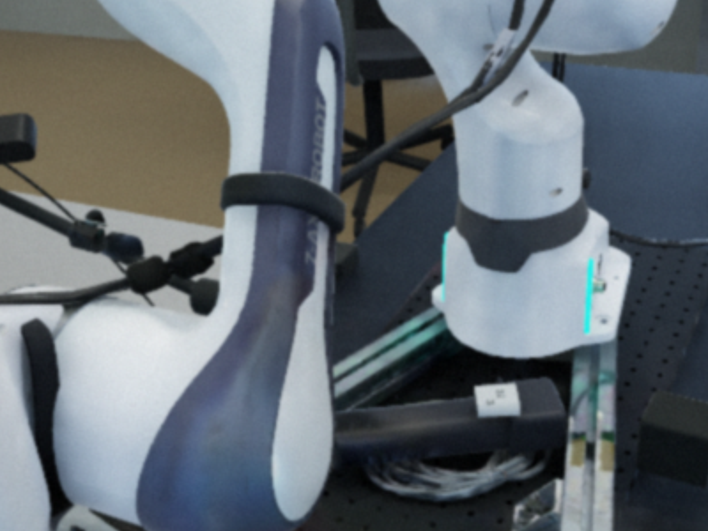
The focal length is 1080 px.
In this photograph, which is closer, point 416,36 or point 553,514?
point 553,514

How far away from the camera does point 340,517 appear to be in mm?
930

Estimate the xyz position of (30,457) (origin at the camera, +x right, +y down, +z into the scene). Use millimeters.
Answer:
(-128, 76, 421)

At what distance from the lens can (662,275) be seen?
4.045 ft

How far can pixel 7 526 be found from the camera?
1.331ft

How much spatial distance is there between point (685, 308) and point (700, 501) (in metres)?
0.288

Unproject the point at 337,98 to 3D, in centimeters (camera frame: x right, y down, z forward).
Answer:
(-0.8, -7.6, 49.3)

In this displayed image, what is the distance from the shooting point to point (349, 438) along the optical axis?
3.065ft

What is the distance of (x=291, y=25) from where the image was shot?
0.461 metres

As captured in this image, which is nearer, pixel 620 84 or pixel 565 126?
pixel 565 126

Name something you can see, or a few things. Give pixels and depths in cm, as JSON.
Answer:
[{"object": "dark cylinder", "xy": [524, 406], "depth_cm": 94.7}]

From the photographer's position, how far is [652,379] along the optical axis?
1.069 metres

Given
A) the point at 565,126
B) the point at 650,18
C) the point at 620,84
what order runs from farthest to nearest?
1. the point at 620,84
2. the point at 565,126
3. the point at 650,18

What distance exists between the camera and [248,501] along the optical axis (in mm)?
423

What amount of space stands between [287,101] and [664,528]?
2.014ft

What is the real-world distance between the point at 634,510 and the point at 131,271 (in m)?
0.602

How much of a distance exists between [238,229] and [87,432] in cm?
10.4

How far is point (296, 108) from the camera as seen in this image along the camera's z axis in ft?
1.493
